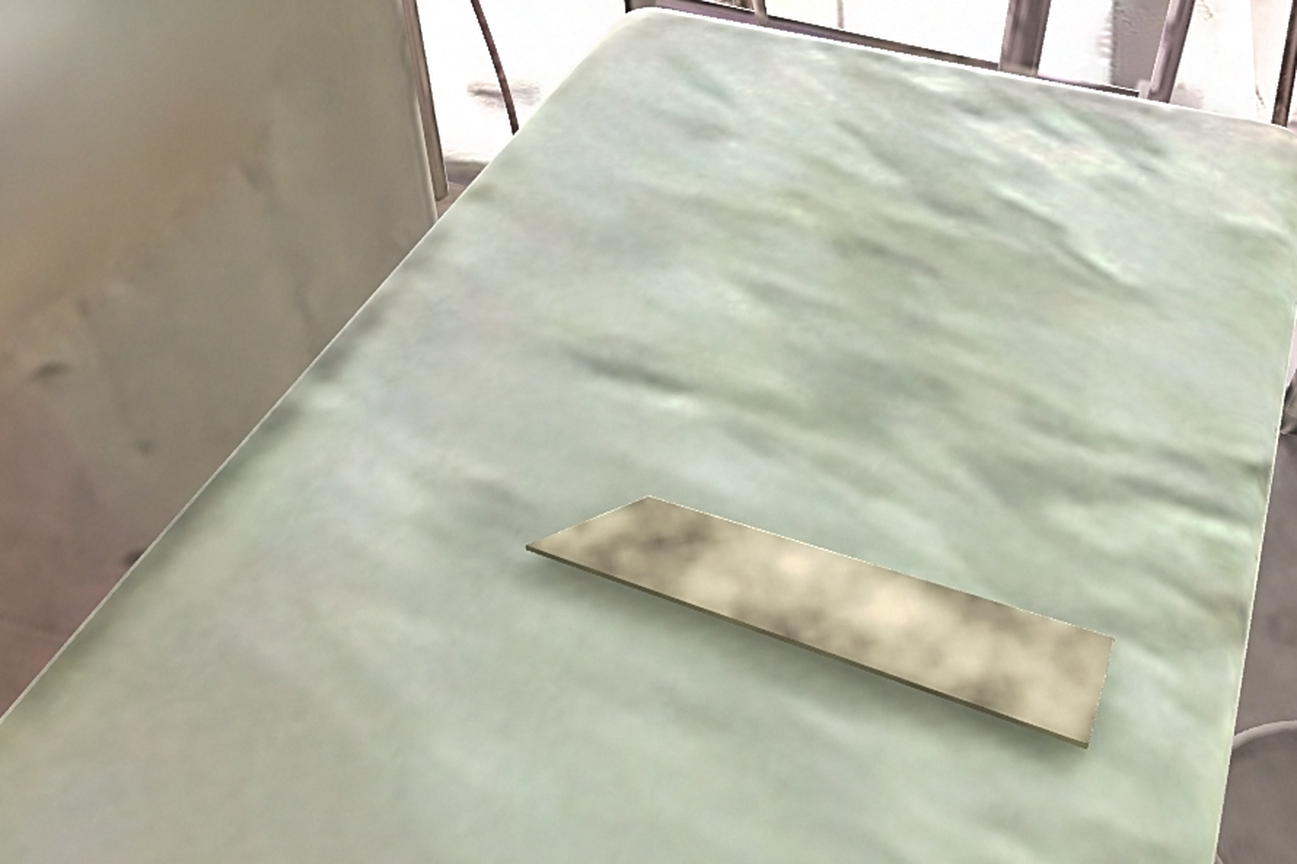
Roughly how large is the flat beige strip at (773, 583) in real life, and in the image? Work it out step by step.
Real size ≈ 5.6 cm
Endpoints: (585, 521), (1101, 693)
Apparent size = √((1101 − 585)² + (693 − 521)²) = 544 px
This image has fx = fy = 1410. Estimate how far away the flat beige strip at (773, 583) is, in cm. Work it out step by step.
Depth = focal length × real size / apparent size = 1410 × 5.6 / 544 = 14.5 cm
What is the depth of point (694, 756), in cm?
13.2
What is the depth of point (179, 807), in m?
0.126
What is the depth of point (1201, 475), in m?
0.161
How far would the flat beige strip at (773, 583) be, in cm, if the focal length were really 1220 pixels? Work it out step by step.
Depth = focal length × real size / apparent size = 1220 × 5.6 / 544 = 12.6 cm
